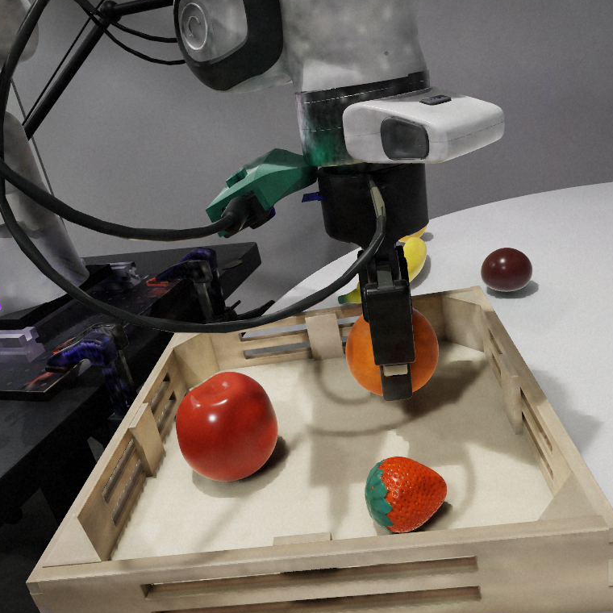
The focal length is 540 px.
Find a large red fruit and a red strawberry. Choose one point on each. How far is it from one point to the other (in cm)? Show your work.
Large red fruit: pixel (246, 431), depth: about 37.2 cm
Red strawberry: pixel (398, 481), depth: about 31.4 cm
Gap across the image: about 9.5 cm
Depth gap = 37.2 - 31.4 = 5.8 cm
Distance = sqrt(gap across the image^2 + depth gap^2) = sqrt(9.5^2 + 5.8^2) = 11.1 cm
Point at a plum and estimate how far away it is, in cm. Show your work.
Position in the image: (498, 276)
Edges: (506, 247), (506, 290)
Size in the image = 290 - 247 = 43 px
True size: about 4.7 cm
Distance from the camera = focal length * true size / size in the image = 540 * 4.7 / 43 = 59.0 cm
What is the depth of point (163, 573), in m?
0.276
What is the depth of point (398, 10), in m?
0.312
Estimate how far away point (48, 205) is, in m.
0.230
